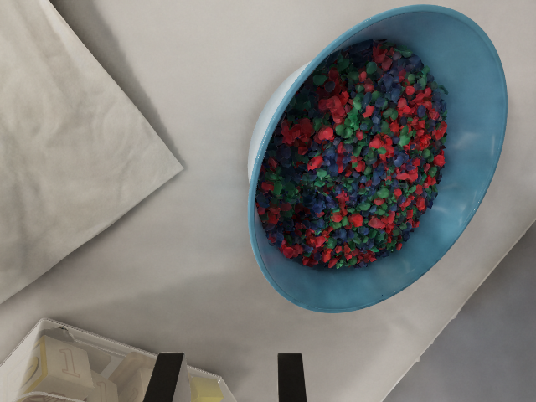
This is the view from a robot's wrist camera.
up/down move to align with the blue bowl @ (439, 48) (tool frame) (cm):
up 8
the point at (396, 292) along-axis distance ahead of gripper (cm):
12
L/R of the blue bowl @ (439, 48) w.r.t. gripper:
right
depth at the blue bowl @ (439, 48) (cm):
20
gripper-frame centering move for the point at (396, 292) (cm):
right 10 / down 7
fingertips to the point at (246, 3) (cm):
18
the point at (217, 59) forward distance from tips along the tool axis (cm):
13
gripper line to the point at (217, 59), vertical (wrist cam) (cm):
up 8
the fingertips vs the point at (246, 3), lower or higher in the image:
lower
